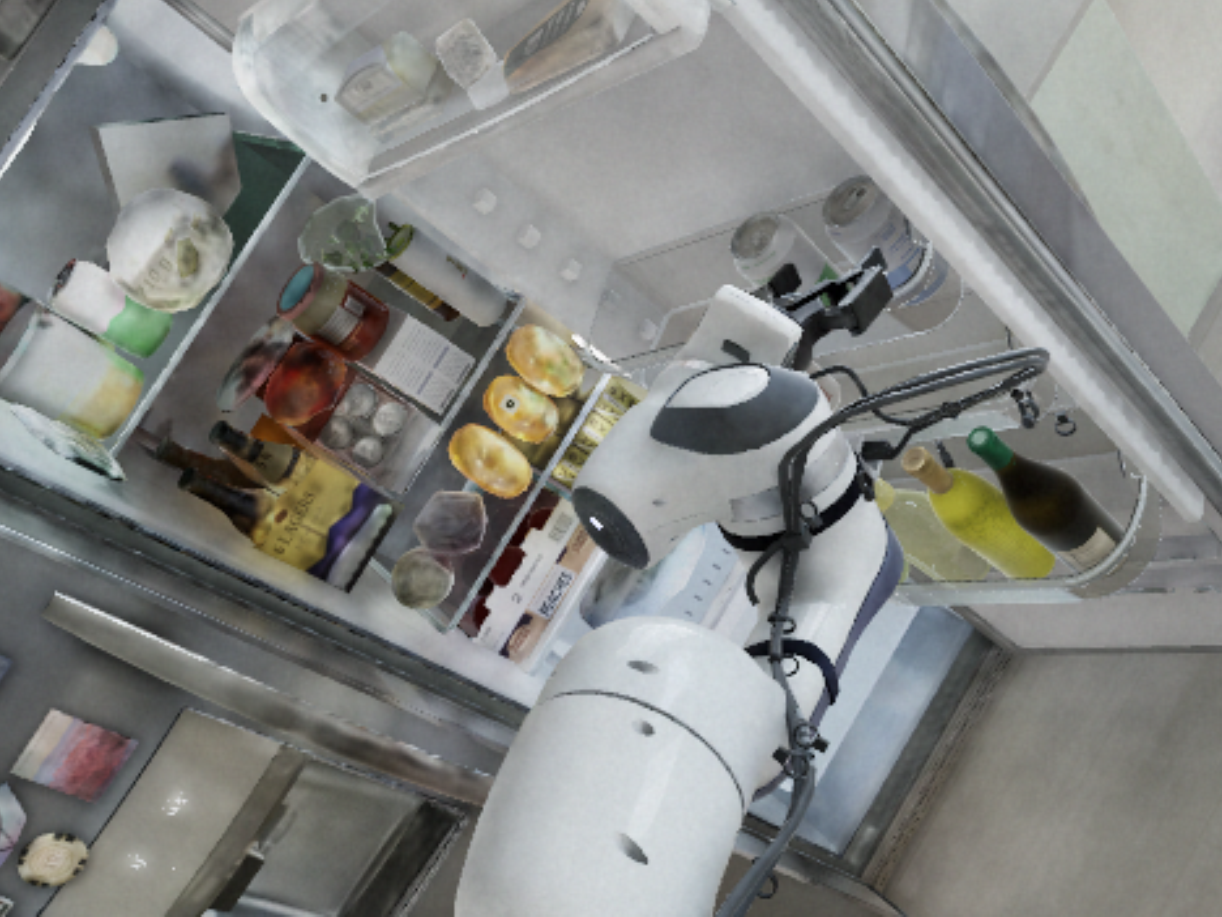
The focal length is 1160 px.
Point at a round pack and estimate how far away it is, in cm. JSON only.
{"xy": [165, 244], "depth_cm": 119.7}
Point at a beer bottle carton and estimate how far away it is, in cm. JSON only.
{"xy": [314, 542], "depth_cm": 135.0}
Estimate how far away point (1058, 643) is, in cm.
176.6
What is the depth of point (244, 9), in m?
0.967
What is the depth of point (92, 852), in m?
1.094
